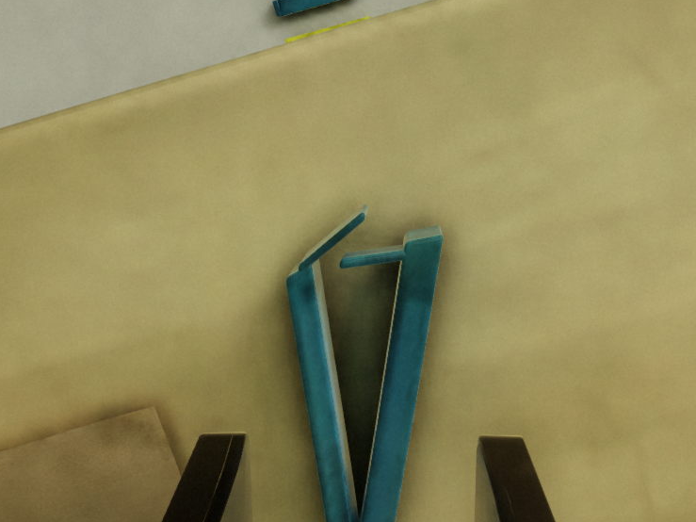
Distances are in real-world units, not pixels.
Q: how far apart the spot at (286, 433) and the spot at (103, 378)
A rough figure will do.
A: 0.04 meters
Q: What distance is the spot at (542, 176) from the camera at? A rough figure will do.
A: 0.13 meters
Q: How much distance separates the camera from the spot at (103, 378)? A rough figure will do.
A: 0.14 meters
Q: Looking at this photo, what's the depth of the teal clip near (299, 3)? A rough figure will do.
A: 0.51 meters
